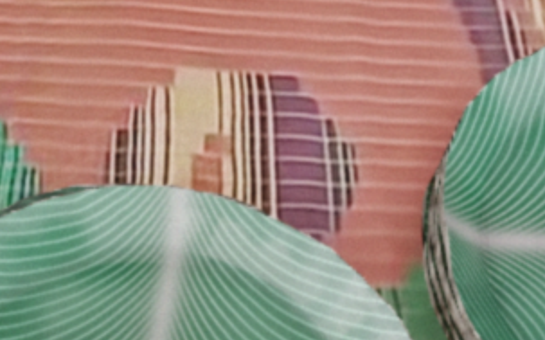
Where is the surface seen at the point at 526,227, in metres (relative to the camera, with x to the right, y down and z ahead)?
(0.159, 0.036, 0.452)

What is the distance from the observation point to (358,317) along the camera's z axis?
397mm

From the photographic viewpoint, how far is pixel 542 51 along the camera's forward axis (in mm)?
491

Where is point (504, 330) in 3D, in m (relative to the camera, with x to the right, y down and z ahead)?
(0.134, 0.092, 0.411)

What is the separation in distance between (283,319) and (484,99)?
19.6cm

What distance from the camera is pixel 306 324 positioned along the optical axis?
0.411 m

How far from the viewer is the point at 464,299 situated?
15.75 inches

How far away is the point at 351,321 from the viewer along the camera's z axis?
0.399m

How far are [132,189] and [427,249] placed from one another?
0.185m

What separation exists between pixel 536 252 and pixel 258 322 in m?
0.179

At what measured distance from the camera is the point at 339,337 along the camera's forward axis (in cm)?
40.2

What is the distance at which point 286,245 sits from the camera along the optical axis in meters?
0.414

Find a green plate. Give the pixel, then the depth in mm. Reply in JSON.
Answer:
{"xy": [457, 339], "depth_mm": 411}

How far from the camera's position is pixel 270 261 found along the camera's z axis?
0.418 metres
